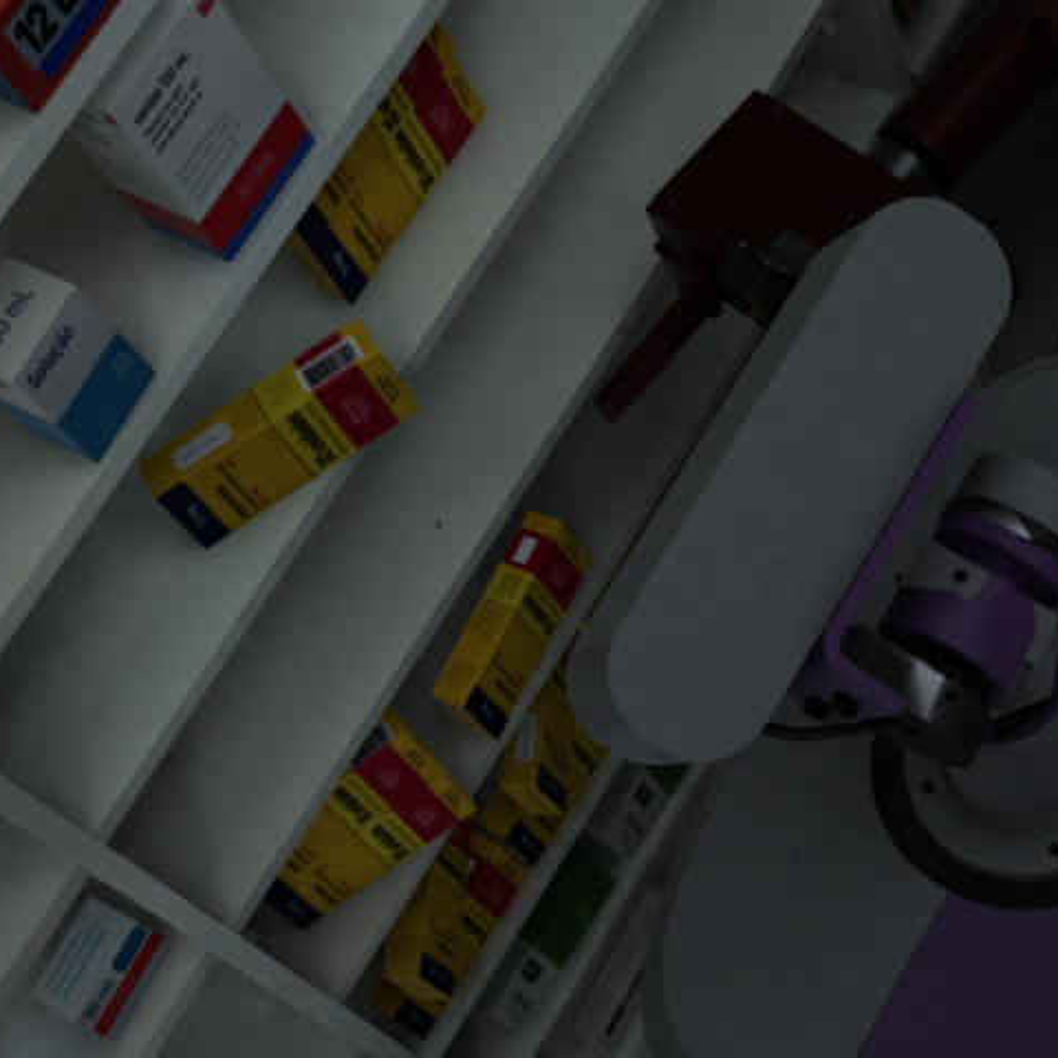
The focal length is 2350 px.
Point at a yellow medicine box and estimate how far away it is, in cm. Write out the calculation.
Location: (250, 428)
Opposite edges: (167, 509), (389, 362)
Size in the image = √((389 - 167)² + (509 - 362)²) = 266 px
Actual size ≈ 12.0 cm
Depth = focal length × actual size / size in the image = 2350 × 12.0 / 266 = 106.0 cm
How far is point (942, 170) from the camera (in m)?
1.124
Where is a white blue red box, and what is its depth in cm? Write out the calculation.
Location: (115, 984)
Opposite edges: (71, 1020), (132, 918)
Size in the image = √((132 - 71)² + (1020 - 918)²) = 119 px
Actual size ≈ 5.5 cm
Depth = focal length × actual size / size in the image = 2350 × 5.5 / 119 = 108.6 cm
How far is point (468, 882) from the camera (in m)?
1.399
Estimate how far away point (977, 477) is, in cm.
59.3
